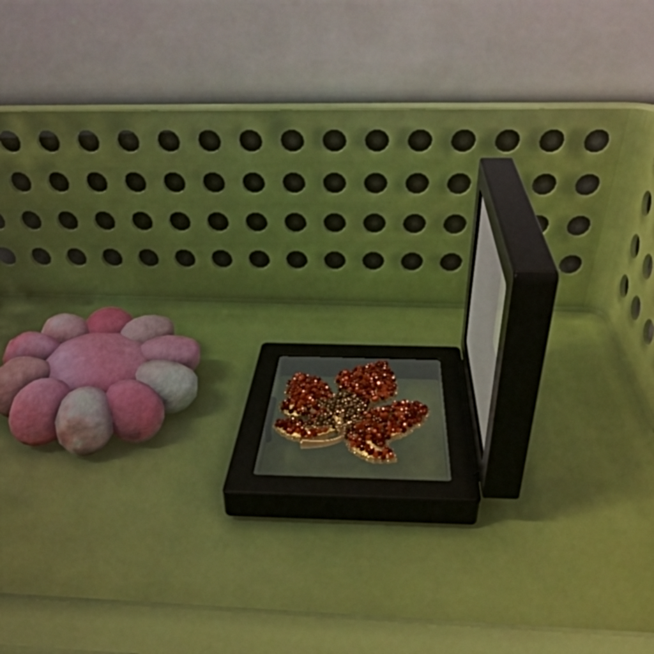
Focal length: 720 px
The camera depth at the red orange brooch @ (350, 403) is 21.0 centimeters.
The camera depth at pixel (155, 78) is 25.6 centimeters.
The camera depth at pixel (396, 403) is 21.0 centimeters.
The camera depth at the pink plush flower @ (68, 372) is 22.4 centimeters.
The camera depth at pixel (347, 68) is 24.7 centimeters.
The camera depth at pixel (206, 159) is 25.8 centimeters.
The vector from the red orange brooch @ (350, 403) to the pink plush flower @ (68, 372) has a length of 8.9 centimeters.
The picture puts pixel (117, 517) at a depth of 19.6 centimeters.
